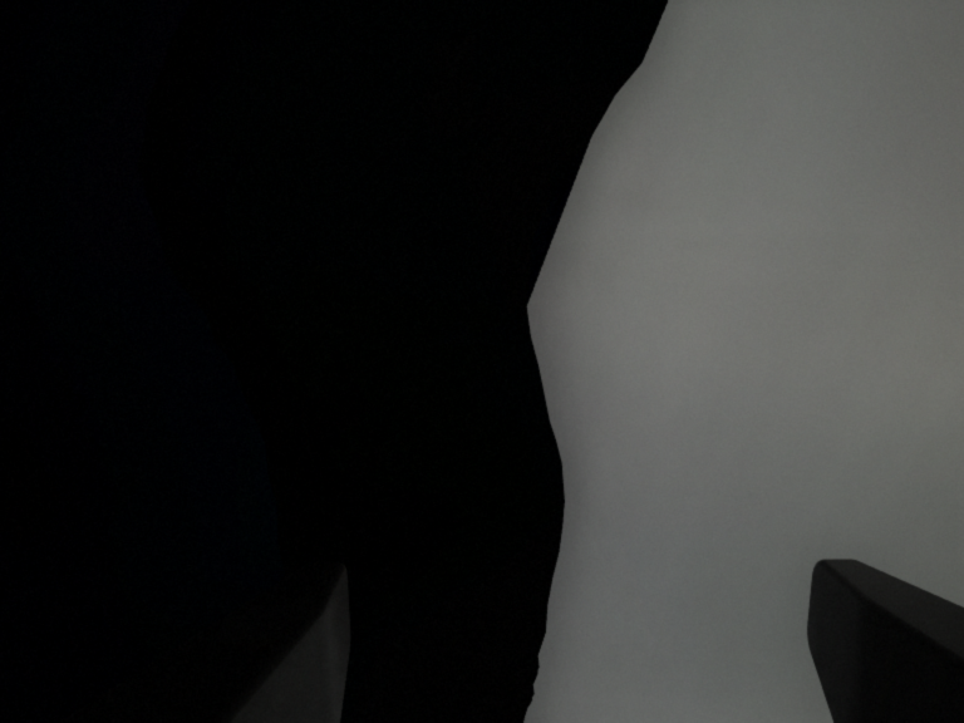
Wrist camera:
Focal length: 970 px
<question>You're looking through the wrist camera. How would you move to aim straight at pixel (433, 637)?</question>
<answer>In its own frame, the gripper should go toward pixel (433, 637) by 1.7 centimetres to the left and 1.8 centimetres down.</answer>
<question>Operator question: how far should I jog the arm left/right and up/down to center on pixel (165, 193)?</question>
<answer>Aligning the claw with pixel (165, 193) in the gripper's frame takes 4.8 centimetres to the left and 4.3 centimetres up.</answer>
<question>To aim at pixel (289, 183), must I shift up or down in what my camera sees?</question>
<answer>From the wrist cam's viewpoint, getting the tool on pixel (289, 183) means going up.</answer>
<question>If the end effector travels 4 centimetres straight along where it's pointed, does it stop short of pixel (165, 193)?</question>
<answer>No</answer>
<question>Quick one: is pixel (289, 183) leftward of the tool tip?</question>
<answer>Yes</answer>
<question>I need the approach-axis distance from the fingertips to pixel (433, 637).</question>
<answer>The along-axis distance from the fingertips to pixel (433, 637) works out to 2.3 centimetres.</answer>
